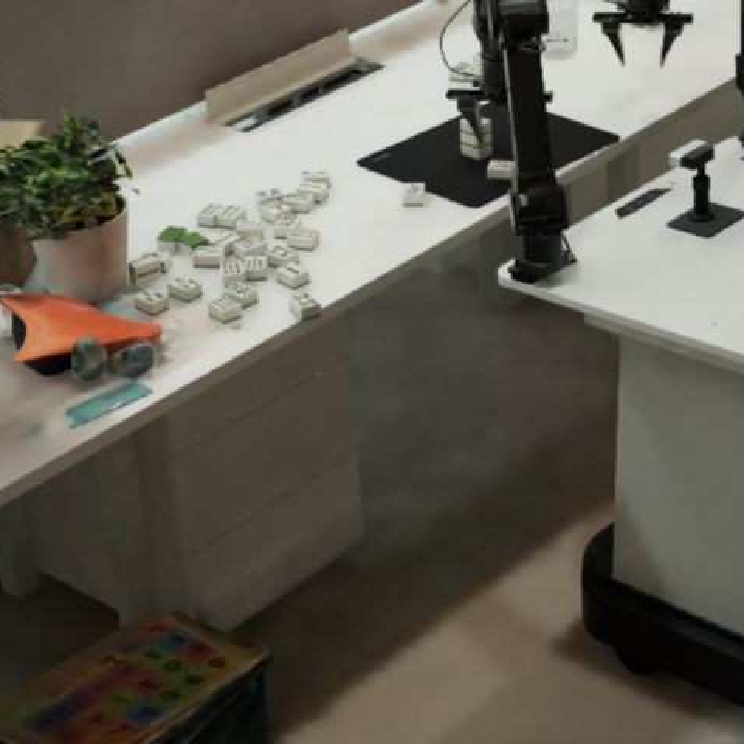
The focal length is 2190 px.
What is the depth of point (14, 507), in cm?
386.5
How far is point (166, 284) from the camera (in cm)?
334.5
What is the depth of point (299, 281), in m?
3.310
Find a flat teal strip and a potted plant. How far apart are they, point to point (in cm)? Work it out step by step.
Flat teal strip: at (96, 403), depth ≈ 303.2 cm
Potted plant: at (78, 222), depth ≈ 326.7 cm
Difference in the image plane ≈ 27.6 cm
Depth difference = 326.7 - 303.2 = 23.5 cm
Straight-line distance = sqrt(difference in the image plane^2 + depth difference^2) = sqrt(27.6^2 + 23.5^2) = 36.2 cm
